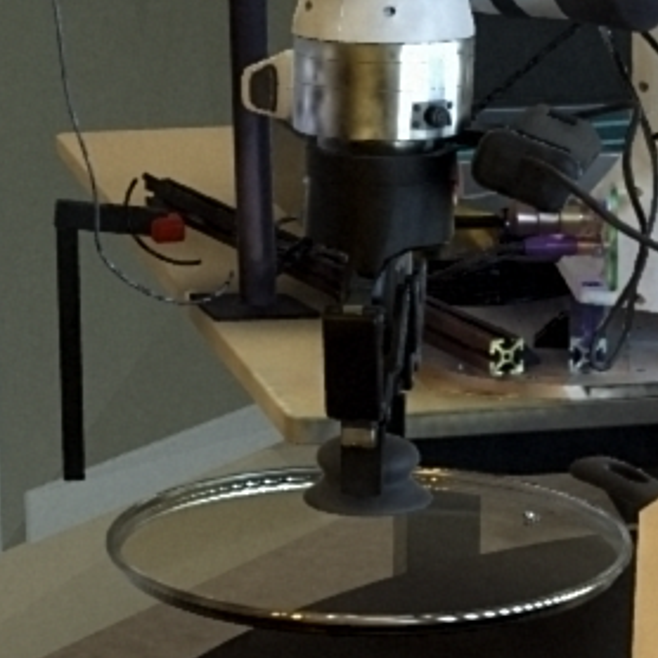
- At what distance from the camera does the point at (621, 95) appear? Report lengths in feet.
- Maybe 7.2 ft.
- At what distance from the camera does the glass lid at (334, 571) appear? Report lengths in feet.
- Maybe 3.9 ft.
- At what distance from the camera does the point at (171, 242) appear? Report lengths in feet.
- Maybe 7.4 ft.
- At what distance from the camera does the point at (157, 188) appear? Report lengths in feet.
- Maybe 7.6 ft.
